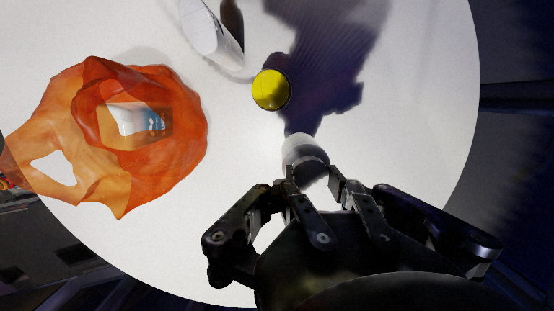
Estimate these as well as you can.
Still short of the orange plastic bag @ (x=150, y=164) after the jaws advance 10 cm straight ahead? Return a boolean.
false
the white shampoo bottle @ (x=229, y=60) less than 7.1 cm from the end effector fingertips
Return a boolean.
false
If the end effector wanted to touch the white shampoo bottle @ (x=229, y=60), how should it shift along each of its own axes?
left: 9.2 cm, up: 11.8 cm and forward: 6.7 cm
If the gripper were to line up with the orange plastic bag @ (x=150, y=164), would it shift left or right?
left
